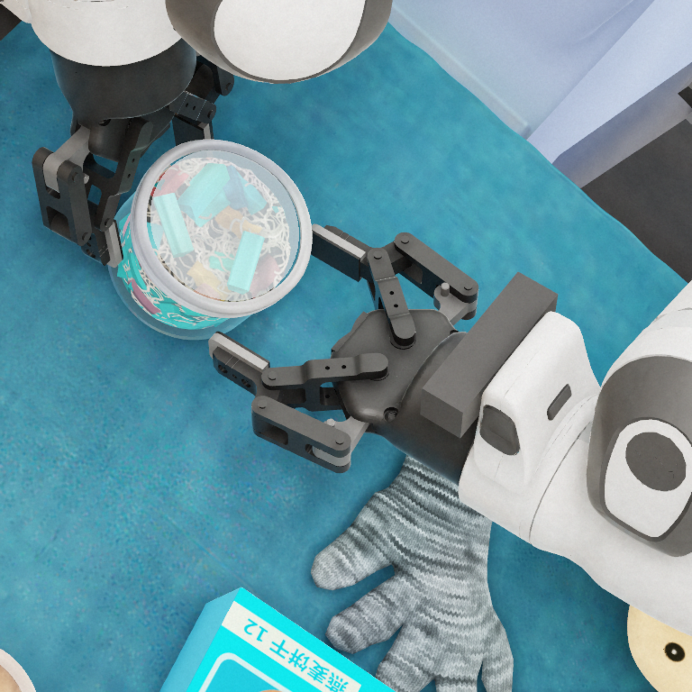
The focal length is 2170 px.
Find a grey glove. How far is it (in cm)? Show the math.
Pixel: (431, 514)
Edges: (391, 482), (422, 688)
Size in the image = sqrt((422 - 391)^2 + (688 - 482)^2) = 208 px
Physical size ≈ 12.1 cm
Depth = focal length * physical size / size in the image = 2170 * 12.1 / 208 = 126.2 cm
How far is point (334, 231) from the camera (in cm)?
124.7
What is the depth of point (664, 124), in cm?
149.3
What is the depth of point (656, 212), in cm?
153.4
